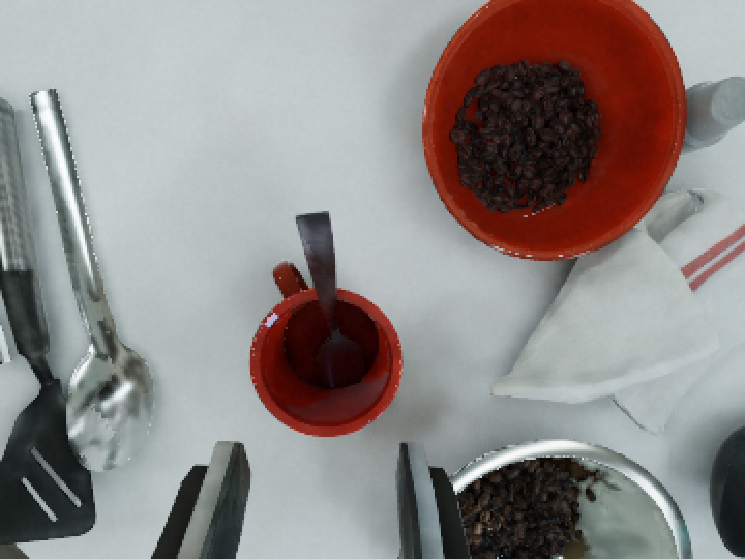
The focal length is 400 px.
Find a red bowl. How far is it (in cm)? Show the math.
Pixel: (547, 21)
Endpoints: (422, 120), (686, 120)
Size in the image = 686 - 422 = 264 px
Physical size ≈ 16.4 cm
Distance = focal length · physical size / size in the image = 400 · 16.4 / 264 = 24.8 cm
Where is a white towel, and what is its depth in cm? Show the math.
Pixel: (692, 270)
Endpoints: (568, 403), (742, 215)
Size in the image = √((742 - 568)² + (403 - 215)²) = 256 px
Physical size ≈ 17.5 cm
Distance = focal length · physical size / size in the image = 400 · 17.5 / 256 = 27.3 cm
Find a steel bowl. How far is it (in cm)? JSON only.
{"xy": [638, 543], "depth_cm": 29.2}
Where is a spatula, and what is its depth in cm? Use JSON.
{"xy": [13, 249], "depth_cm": 28.1}
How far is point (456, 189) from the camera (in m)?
0.288
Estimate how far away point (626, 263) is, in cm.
26.6
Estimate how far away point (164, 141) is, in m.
0.295
